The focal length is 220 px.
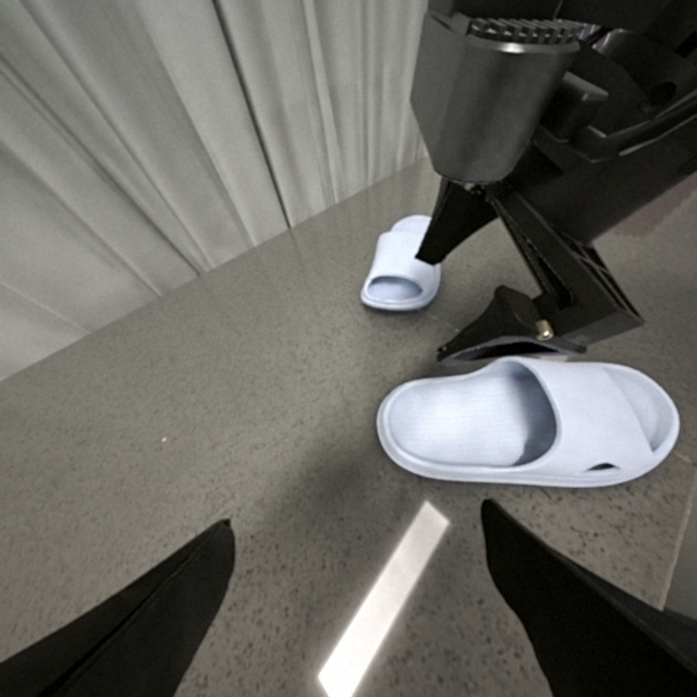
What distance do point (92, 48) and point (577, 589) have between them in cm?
51.1

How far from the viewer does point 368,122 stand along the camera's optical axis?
47.3 cm

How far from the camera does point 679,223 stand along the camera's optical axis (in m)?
0.34

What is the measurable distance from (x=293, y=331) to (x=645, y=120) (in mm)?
291

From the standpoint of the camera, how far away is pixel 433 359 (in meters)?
0.25

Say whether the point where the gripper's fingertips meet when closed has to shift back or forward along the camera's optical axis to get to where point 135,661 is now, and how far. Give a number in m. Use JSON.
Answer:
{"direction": "back", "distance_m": 0.041}

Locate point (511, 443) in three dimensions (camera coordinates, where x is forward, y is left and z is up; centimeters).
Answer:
(18.3, -13.7, -8.0)

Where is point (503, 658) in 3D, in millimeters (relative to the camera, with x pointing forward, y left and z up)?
(132, -94, -188)

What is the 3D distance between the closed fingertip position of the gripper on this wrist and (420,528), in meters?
0.12

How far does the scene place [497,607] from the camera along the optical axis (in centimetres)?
14.4

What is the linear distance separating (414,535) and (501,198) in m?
0.23

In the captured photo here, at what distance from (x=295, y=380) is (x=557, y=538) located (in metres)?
0.26

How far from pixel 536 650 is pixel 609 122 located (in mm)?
169

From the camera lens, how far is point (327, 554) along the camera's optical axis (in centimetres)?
16.7

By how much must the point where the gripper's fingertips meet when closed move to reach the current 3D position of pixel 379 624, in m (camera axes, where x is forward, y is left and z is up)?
(0.062, -0.015, -0.114)

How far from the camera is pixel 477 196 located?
0.16 metres

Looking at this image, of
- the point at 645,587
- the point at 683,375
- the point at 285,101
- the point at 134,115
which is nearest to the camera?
the point at 645,587

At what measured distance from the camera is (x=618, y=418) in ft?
0.51

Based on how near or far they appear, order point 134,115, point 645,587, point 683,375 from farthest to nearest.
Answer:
1. point 134,115
2. point 683,375
3. point 645,587

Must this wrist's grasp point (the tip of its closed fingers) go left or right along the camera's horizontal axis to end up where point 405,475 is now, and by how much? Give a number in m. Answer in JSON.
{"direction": "right", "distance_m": 0.045}

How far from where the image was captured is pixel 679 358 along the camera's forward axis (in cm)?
22.1

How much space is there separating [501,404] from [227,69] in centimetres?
53.2

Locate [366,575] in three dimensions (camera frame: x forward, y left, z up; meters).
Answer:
(0.159, -0.013, -0.166)

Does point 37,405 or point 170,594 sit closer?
point 170,594

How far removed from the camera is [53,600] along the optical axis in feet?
0.56

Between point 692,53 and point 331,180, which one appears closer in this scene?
point 692,53

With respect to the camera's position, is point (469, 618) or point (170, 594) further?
point (469, 618)
